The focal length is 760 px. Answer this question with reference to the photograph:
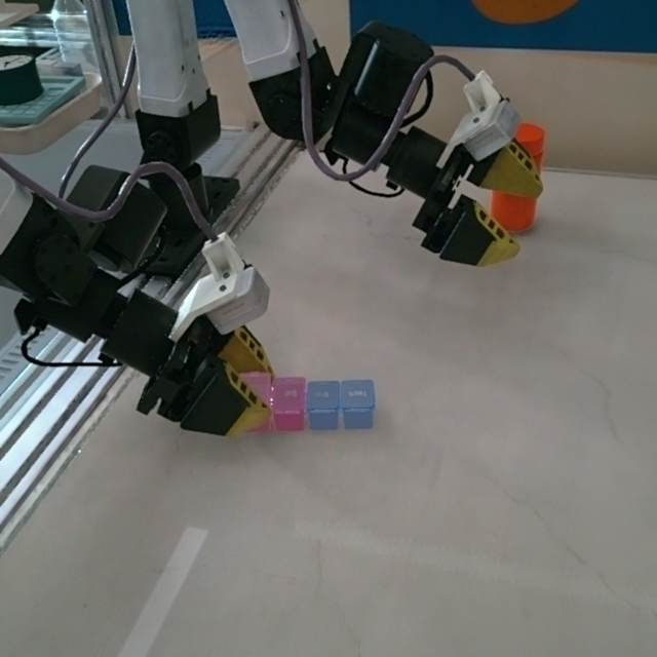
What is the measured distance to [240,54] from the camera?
3.615 ft

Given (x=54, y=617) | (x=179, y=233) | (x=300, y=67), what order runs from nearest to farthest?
(x=54, y=617), (x=300, y=67), (x=179, y=233)

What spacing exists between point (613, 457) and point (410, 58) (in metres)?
0.374

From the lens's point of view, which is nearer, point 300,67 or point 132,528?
point 132,528

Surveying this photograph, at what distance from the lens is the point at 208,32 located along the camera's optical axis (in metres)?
1.095

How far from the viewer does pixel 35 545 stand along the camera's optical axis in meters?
0.565

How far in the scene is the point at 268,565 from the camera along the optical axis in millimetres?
540

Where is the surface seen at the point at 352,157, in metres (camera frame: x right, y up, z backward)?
(0.023, 0.165, -0.738)

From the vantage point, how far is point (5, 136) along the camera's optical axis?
108.2 cm

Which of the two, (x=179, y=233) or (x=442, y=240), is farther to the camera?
(x=179, y=233)

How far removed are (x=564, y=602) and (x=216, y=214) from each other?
58.8cm

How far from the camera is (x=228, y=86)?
1.138m

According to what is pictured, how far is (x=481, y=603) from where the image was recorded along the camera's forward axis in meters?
0.508

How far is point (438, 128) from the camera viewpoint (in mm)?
1082

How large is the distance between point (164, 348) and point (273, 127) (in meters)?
0.271

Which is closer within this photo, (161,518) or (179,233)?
(161,518)

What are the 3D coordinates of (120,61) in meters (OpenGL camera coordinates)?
(-0.317, 0.408, -1.164)

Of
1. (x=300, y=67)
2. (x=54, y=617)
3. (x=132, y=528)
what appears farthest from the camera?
(x=300, y=67)

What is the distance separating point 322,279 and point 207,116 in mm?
213

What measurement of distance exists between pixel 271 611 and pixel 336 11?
80.3cm

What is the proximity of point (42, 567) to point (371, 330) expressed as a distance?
1.185 ft

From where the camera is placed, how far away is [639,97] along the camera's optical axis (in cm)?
97.9

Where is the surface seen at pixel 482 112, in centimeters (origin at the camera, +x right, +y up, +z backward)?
(13.6, 19.1, -67.4)
